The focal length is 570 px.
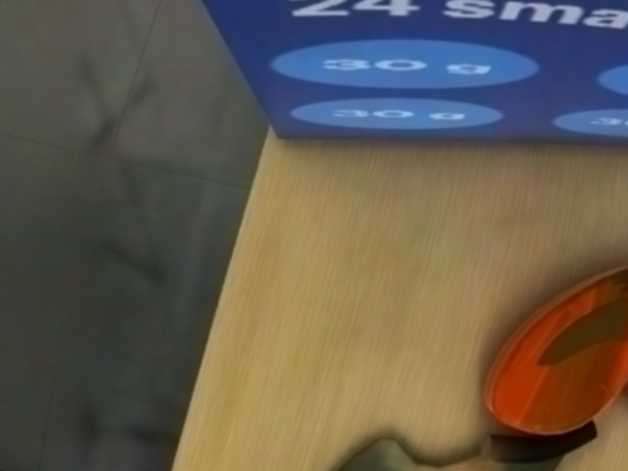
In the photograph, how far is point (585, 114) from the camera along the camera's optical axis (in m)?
0.29

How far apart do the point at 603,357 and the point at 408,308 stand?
0.410ft

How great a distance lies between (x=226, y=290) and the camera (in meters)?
0.36

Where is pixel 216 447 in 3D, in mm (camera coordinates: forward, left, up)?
(352, 62, -140)

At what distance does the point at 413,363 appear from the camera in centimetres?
34.8

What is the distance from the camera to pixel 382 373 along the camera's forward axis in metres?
0.35

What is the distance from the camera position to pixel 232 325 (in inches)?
14.14

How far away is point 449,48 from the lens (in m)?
0.22

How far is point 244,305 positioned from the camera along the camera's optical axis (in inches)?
14.17

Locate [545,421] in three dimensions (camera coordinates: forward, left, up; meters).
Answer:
(0.298, -0.134, -0.108)

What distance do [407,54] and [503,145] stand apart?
0.516 feet

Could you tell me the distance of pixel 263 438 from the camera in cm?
35.0

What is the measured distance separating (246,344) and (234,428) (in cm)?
5.7

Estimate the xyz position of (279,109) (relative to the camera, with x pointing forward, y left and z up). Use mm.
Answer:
(306, 19, 69)

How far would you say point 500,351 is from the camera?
0.34 meters

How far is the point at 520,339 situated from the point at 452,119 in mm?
133

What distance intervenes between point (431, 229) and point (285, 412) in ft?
0.49

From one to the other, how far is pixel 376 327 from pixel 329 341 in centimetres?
3.0
